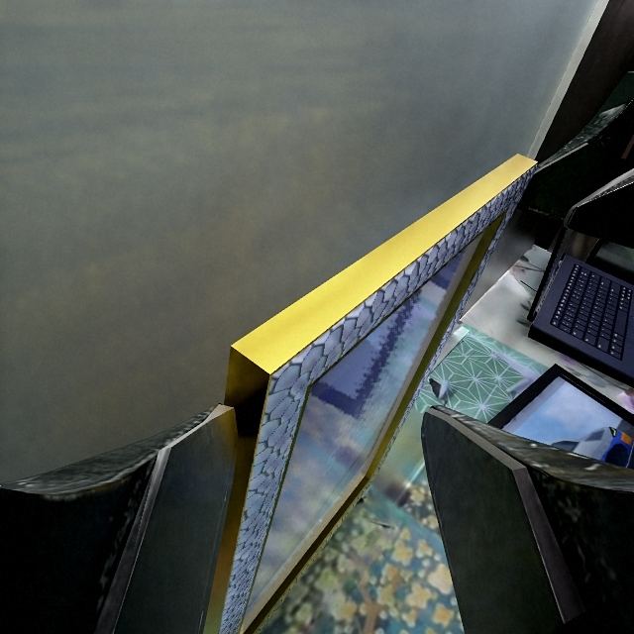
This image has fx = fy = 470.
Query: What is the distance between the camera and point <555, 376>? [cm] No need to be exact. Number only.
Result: 72
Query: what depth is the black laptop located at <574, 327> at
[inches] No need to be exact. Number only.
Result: 32
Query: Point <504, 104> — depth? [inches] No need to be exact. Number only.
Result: 18
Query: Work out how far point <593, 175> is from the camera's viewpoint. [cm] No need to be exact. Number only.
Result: 31
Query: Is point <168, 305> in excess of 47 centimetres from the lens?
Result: nope
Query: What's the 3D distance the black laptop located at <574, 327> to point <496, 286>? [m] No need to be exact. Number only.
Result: 0.17
